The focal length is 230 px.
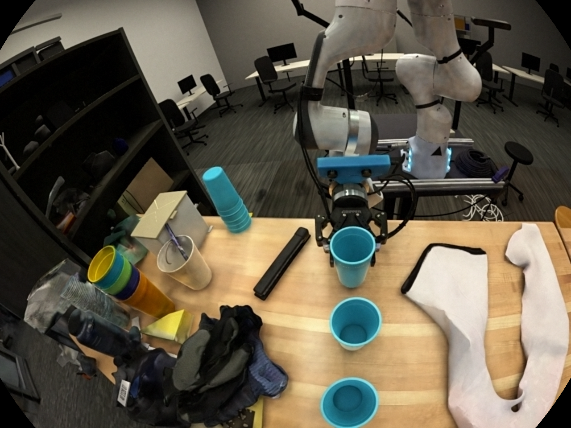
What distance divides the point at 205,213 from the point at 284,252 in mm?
1236

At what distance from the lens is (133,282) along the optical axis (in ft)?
1.212

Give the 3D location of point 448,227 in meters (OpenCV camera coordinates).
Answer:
(0.410, 0.033, 0.466)

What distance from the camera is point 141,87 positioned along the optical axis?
1.049 metres

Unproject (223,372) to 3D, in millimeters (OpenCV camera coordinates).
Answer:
(-106, 269, 310)

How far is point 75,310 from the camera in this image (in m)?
0.316

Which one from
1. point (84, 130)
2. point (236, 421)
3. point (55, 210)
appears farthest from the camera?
point (84, 130)

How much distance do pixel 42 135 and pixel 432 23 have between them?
148.2cm

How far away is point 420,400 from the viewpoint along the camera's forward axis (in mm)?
247

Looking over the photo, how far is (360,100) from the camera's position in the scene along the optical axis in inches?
15.13

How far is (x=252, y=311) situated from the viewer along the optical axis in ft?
1.334

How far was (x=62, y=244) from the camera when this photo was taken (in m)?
0.657

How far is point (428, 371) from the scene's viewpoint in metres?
0.279

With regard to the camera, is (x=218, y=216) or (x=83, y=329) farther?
(x=218, y=216)

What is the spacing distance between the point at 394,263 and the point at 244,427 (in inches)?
17.78

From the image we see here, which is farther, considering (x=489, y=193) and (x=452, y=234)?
(x=489, y=193)

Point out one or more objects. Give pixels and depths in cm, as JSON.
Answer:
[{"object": "light blue cup", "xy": [352, 248], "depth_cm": 41.5}, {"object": "crumpled dark fabric", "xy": [263, 379], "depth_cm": 31.2}, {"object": "whitish plastic cup", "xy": [180, 258], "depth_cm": 52.6}, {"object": "white cloth", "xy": [439, 289], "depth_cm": 35.8}, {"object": "dark flask", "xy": [81, 324], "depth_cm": 29.4}]

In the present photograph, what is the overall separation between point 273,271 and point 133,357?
407mm
